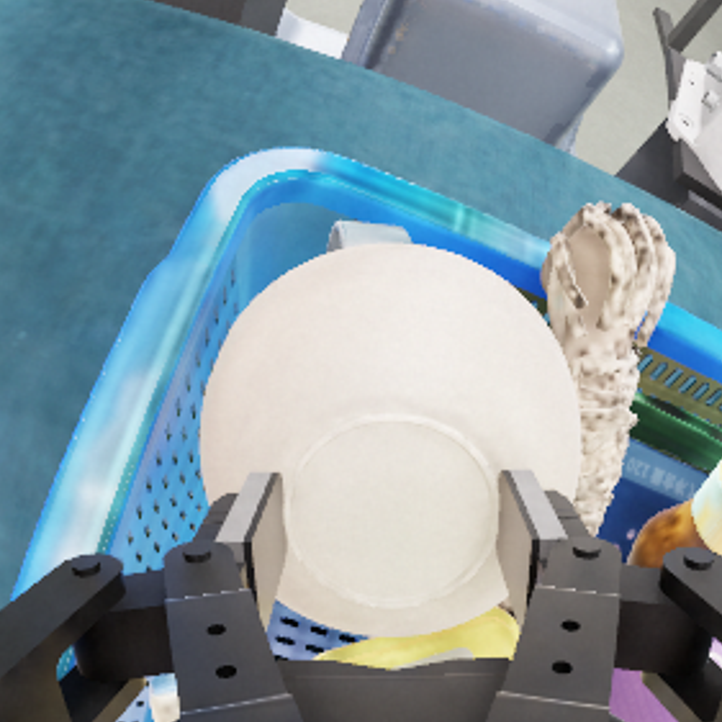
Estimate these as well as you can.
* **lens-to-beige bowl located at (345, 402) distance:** 15.2cm
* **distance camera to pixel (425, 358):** 15.2cm
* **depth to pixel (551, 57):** 54.4cm
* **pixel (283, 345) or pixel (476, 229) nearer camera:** pixel (283, 345)
